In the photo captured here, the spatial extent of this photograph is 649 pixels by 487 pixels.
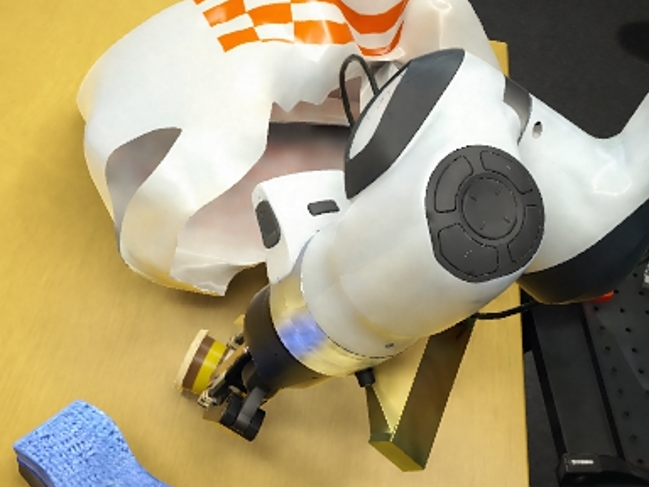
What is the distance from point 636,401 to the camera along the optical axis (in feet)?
3.435

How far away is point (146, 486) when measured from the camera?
0.761 metres

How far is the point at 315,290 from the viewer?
661mm

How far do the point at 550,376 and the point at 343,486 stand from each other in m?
0.299

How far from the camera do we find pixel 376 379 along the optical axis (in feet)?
2.386

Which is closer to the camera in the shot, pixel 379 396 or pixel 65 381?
pixel 379 396

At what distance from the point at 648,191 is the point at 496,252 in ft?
0.433

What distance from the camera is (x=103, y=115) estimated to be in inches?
35.68

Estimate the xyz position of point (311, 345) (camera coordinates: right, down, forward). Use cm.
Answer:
(-0.8, 6.1, 68.4)

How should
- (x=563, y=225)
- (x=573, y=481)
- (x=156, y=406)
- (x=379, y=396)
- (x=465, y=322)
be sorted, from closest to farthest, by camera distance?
(x=563, y=225) < (x=379, y=396) < (x=465, y=322) < (x=156, y=406) < (x=573, y=481)

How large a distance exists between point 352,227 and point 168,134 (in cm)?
51.9

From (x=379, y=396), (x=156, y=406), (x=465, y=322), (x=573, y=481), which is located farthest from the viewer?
(x=573, y=481)

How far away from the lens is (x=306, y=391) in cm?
90.8

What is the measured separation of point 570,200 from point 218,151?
0.955ft

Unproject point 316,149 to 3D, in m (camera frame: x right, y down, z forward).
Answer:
(-0.007, -0.091, 1.118)

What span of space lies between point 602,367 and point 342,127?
0.337m

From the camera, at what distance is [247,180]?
1070mm

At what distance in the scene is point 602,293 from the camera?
694 millimetres

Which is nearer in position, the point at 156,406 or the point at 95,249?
the point at 156,406

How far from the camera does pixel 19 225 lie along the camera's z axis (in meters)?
0.992

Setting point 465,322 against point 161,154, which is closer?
point 465,322

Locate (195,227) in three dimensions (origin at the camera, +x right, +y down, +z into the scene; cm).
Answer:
(-10.9, -1.4, 96.8)

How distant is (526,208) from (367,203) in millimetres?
84
